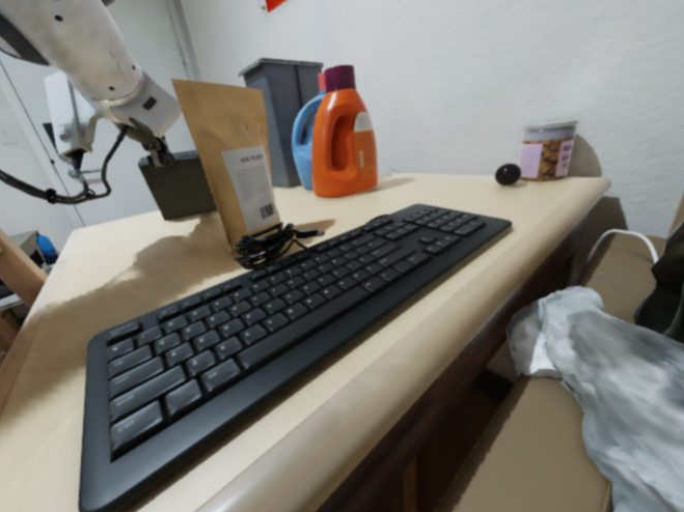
Let me know the depth of the black keyboard near (167, 387). (in cm)
About 15.8 cm.
What's the depth to the clear jar near (541, 146)? (in cm)
About 54.5 cm.
The brown coffee bag near (243, 164) or the orange detergent bottle near (346, 145), which one's closer?
The brown coffee bag.
Which one is closer to the lens, point (609, 393) or point (366, 67), in this image?
Point (609, 393).
